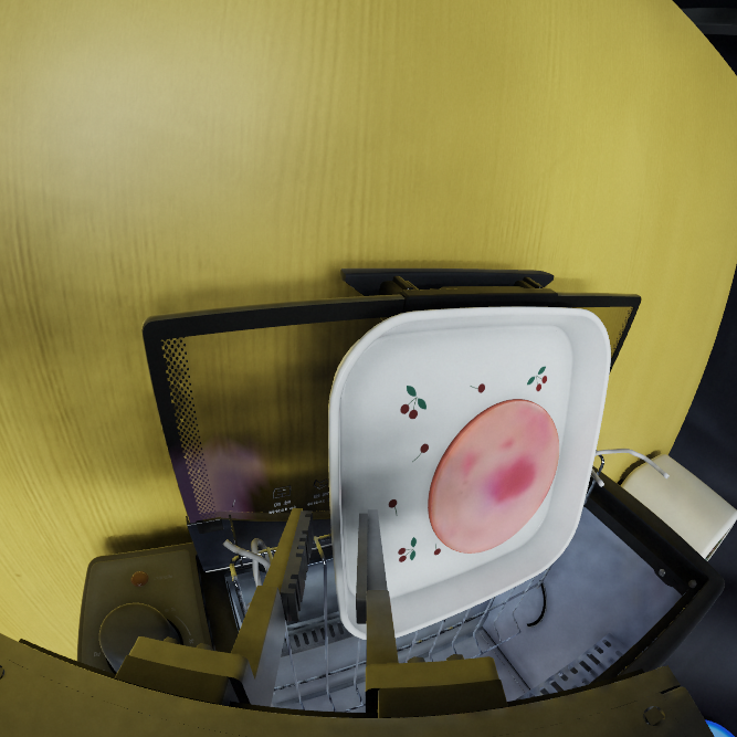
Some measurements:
Prompt: Along the viewing direction, how far away is the spot at (377, 11)? Use a full sentence.
Response: The scene depth at the spot at (377, 11) is 13.6 cm.

Prompt: How far away does the spot at (353, 536) sit from the point where this was shot? Use a full sentence.
Response: The camera is separated from the spot at (353, 536) by 16.2 cm.

Prompt: Guess how far the pink ham slice at (503, 467) is from the lens. Use a full sentence.
Response: In this image, the depth of the pink ham slice at (503, 467) is roughly 18.5 cm.

Prompt: How far does the spot at (429, 568) sit from the pink ham slice at (503, 467)? Use a full sentence.
Response: The real-world distance between the pink ham slice at (503, 467) and the spot at (429, 568) is approximately 6.2 cm.

